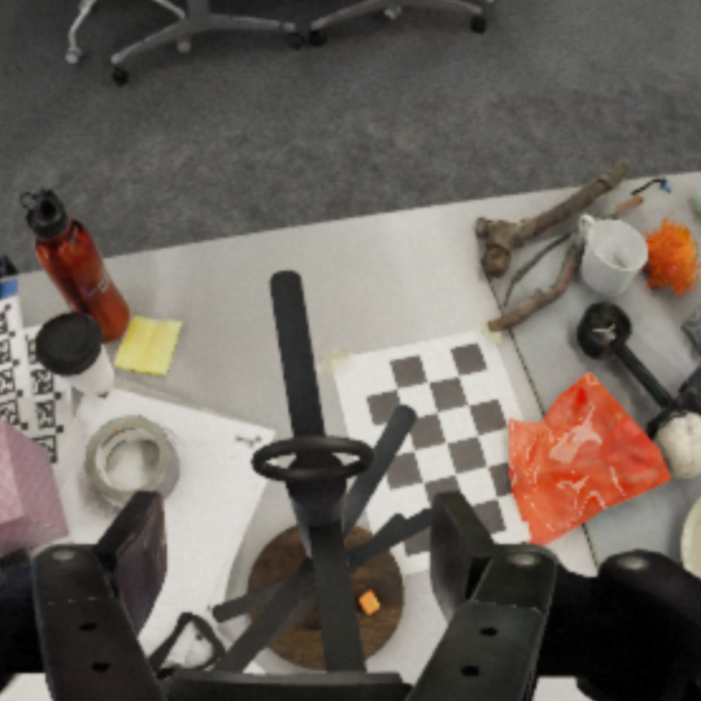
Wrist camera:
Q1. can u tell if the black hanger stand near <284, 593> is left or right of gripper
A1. left

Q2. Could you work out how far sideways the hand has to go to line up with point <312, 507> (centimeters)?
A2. 0.3 right

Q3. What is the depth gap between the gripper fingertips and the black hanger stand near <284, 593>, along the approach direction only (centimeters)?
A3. 12.1

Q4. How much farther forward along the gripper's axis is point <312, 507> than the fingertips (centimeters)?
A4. 3.2

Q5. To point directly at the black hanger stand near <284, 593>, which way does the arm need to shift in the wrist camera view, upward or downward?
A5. down

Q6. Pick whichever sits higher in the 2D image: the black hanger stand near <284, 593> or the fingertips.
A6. the fingertips

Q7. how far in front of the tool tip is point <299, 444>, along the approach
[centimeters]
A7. 1.0

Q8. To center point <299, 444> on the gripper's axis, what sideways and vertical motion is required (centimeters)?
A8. 0.0 left and 1.8 up

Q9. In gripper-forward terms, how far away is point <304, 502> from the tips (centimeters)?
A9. 3.3

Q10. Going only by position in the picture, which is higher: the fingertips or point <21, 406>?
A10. point <21, 406>

